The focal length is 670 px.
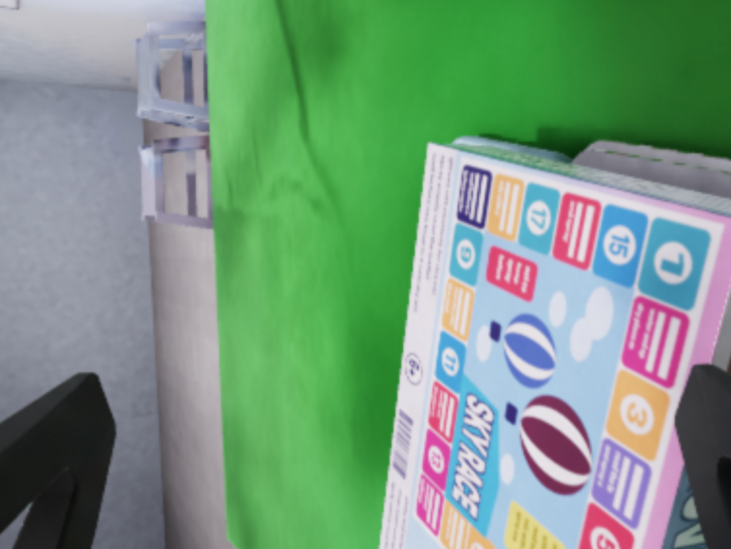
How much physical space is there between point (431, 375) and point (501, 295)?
50mm

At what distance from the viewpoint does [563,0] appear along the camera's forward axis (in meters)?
0.234

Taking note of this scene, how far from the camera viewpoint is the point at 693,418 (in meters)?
0.106

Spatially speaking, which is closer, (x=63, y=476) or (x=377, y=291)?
(x=63, y=476)

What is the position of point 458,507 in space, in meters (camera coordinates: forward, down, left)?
(0.223, 0.079, -0.032)

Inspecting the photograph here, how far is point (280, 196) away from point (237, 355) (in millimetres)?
194

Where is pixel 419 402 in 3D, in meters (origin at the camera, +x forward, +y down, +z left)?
(0.242, 0.047, -0.020)

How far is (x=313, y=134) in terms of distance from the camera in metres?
0.444

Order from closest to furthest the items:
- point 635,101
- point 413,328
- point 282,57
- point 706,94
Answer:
point 706,94
point 635,101
point 413,328
point 282,57

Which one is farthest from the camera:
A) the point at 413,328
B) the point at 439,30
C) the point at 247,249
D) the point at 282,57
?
the point at 247,249

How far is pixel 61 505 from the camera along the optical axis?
100 mm

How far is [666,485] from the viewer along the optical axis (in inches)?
5.83

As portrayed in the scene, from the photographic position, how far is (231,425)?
26.19 inches

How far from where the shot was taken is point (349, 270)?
0.399 m

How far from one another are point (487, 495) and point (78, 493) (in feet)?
0.457

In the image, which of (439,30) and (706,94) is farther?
(439,30)

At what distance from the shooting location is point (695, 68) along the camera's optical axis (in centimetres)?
18.9

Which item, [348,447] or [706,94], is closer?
[706,94]

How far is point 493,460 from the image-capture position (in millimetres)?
204

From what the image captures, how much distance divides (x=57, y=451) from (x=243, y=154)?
51.6cm

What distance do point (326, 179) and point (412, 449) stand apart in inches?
8.73

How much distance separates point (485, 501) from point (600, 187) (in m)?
0.107

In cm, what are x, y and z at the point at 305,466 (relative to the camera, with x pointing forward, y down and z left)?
(48.2, 13.9, 4.3)
